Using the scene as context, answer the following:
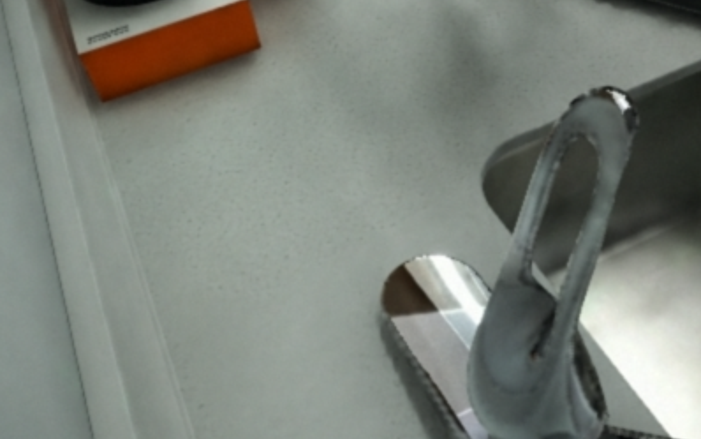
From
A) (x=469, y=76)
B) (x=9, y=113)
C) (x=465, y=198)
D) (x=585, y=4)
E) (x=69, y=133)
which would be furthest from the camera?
(x=585, y=4)

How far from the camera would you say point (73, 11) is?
1.768 ft

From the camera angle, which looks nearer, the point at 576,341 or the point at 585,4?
the point at 576,341

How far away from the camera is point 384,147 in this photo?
1.531 ft

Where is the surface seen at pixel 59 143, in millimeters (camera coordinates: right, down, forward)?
(-142, -37, 354)

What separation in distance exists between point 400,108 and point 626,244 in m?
0.228

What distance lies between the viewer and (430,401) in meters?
0.343

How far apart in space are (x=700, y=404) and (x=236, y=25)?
1.388 ft

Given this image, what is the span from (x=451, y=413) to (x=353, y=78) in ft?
0.897

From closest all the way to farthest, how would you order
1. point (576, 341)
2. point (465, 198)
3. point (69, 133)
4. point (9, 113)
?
point (576, 341) → point (9, 113) → point (69, 133) → point (465, 198)

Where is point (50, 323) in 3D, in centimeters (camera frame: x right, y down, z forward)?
(-10.7, 3.7, 25.8)

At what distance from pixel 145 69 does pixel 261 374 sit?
26.8 cm

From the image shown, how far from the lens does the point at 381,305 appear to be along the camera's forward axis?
375 millimetres

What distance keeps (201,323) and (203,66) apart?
23.0 centimetres

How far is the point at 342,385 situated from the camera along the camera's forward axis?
0.360m

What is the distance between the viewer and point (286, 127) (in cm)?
49.1

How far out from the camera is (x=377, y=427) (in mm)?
343

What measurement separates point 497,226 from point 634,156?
0.193 meters

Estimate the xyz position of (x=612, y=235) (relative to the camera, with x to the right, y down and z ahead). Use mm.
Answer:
(213, 13, 578)

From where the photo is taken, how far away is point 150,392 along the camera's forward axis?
30.5 centimetres

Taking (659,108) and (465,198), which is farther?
(659,108)

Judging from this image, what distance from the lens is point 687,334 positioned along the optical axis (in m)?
0.517

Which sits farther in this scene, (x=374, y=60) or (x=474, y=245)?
(x=374, y=60)
